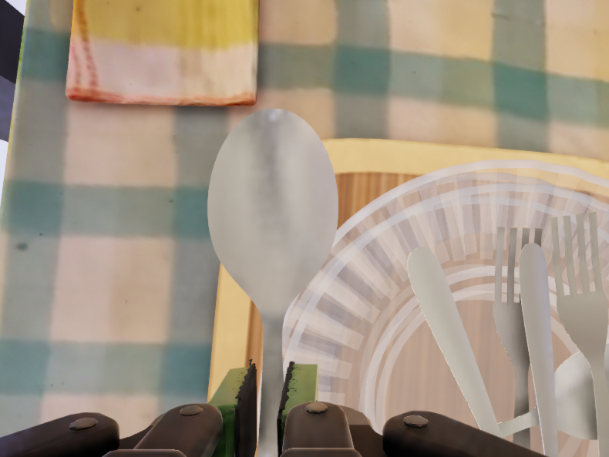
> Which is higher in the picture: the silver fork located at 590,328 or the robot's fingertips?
the silver fork located at 590,328
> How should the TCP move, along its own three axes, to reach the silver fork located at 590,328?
13.0 centimetres right; 1.0 centimetres up; 5.1 centimetres forward
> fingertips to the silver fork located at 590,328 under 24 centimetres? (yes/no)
yes
